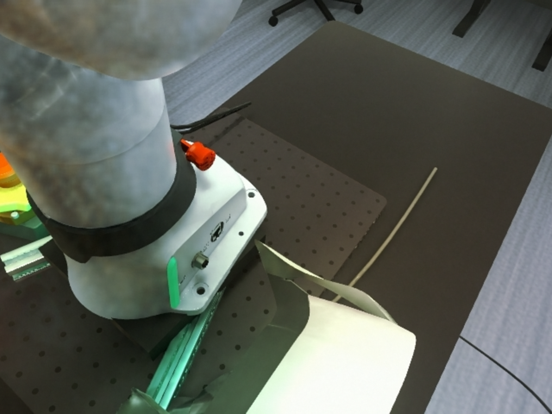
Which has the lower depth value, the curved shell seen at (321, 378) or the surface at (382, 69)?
the curved shell seen at (321, 378)
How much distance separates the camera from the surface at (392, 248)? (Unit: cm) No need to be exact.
about 54 centimetres
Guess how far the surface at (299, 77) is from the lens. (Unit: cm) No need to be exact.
about 75 centimetres
